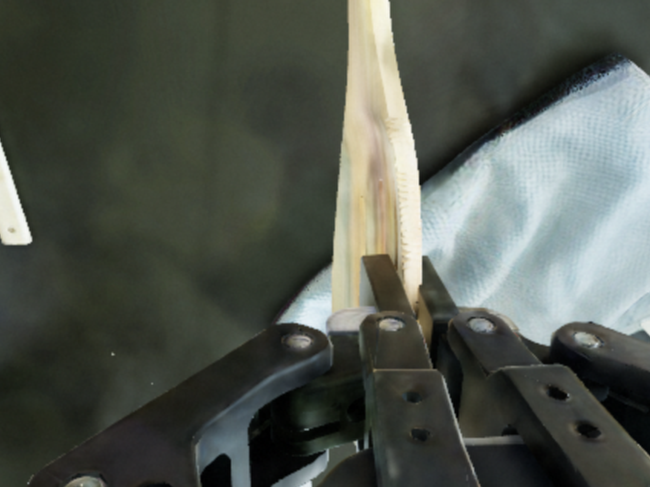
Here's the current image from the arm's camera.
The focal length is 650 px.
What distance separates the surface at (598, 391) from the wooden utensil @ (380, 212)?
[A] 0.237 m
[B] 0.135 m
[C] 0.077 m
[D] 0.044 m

[C]

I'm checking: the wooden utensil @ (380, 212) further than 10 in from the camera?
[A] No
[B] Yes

[A]

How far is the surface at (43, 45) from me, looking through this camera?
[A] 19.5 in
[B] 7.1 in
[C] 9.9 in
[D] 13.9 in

[A]

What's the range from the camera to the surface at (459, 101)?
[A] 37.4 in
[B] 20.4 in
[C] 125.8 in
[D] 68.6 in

[B]

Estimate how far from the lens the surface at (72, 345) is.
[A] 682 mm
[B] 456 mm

[A]

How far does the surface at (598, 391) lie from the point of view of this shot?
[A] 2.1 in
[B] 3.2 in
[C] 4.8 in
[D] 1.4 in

[C]

